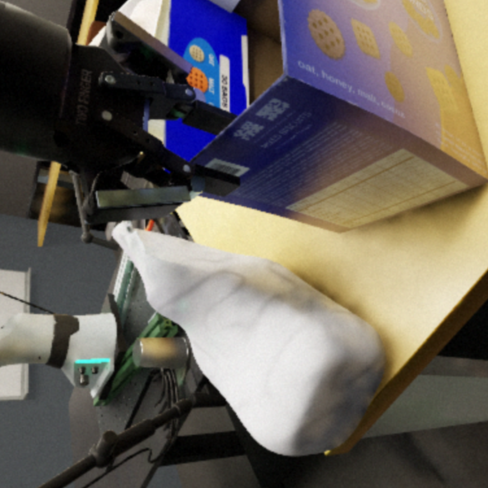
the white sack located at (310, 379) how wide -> Around 6.5 inches, I'd say.
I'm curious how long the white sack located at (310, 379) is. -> 10.8 inches, roughly.
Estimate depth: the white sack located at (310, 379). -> Maybe 12.4 inches.
